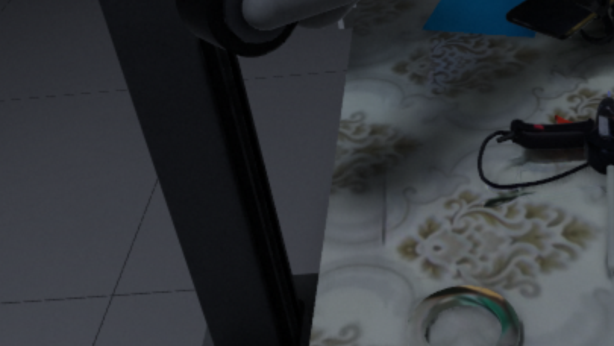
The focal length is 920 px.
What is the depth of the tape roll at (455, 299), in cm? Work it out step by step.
Real span ≈ 9.2 cm
Opposite edges: (407, 329), (519, 329)
Span in the image = 519 − 407 = 112 px
Depth = focal length × real span ÷ span in the image = 920 × 9.2 ÷ 112 = 75.6 cm
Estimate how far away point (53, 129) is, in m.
2.474
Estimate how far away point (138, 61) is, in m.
1.066
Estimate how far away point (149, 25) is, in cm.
104.0
